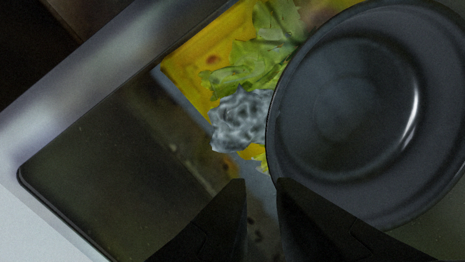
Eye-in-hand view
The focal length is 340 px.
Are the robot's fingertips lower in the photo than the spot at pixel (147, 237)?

No.

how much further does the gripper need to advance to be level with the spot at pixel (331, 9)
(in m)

Approx. 0.282 m.

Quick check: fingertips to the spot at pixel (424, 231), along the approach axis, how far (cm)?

Approx. 21.3 cm.

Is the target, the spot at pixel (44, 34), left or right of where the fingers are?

Left.

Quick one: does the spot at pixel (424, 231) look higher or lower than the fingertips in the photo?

Lower.

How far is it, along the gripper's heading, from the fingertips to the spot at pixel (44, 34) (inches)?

Approx. 8.5 in.

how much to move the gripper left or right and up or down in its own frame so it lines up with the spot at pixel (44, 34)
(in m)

Left 0.170 m and up 0.035 m.

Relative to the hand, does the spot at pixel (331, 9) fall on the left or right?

Right.

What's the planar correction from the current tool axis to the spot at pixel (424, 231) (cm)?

Right 19.8 cm and down 16.7 cm.

